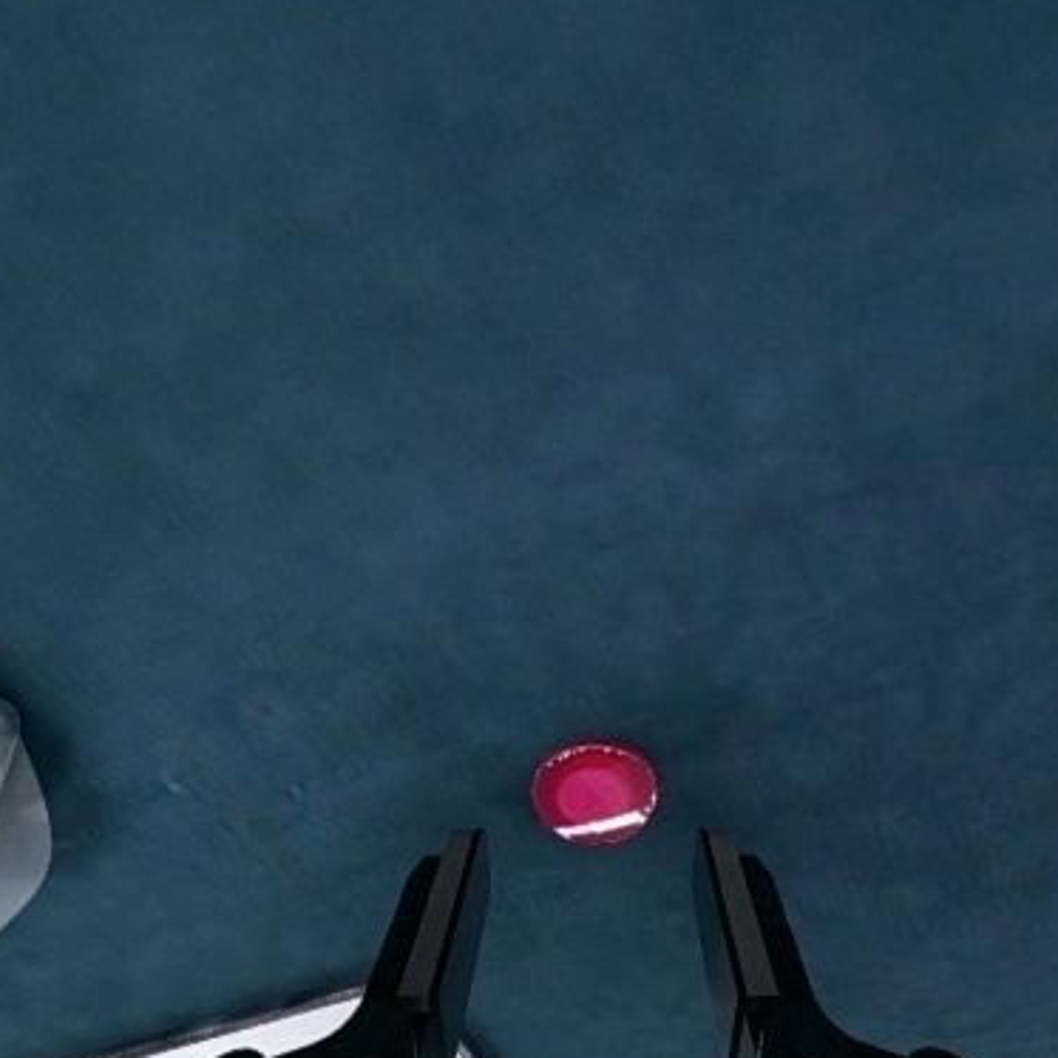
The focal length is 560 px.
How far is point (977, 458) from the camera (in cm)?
11.1
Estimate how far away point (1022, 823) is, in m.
0.148
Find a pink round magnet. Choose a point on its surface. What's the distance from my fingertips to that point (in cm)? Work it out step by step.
Where the fingertips would meet: at (591, 874), depth ~ 12.4 cm
Pink round magnet: at (599, 781), depth ~ 13.4 cm
Ahead = object depth - fingertip depth = 13.4 - 12.4 = 1.0 cm
Right of the fingertips ~ 0.2 cm
Down from the fingertips ~ -1.7 cm
Total distance = sqrt(ahead**2 + right**2 + down**2) = sqrt(1.0**2 + 0.2**2 + (-1.7)**2) = 2.0 cm
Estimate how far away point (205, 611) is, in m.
0.123
